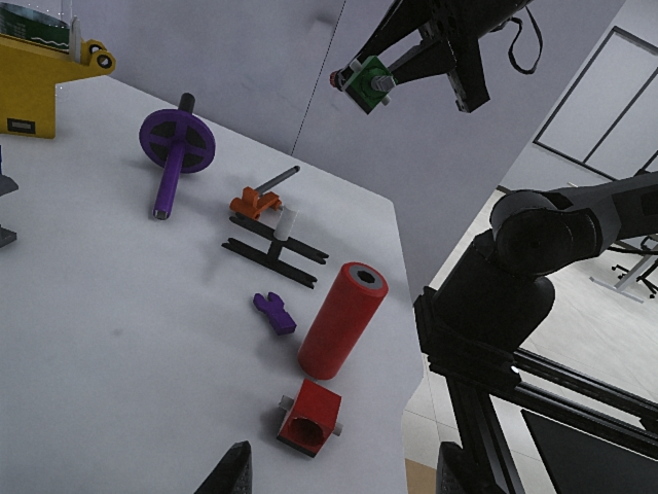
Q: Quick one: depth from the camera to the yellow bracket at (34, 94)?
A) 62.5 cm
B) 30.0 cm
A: B
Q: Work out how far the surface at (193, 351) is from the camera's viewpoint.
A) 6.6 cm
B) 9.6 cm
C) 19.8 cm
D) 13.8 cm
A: C
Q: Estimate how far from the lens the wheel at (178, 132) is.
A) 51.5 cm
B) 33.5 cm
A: B
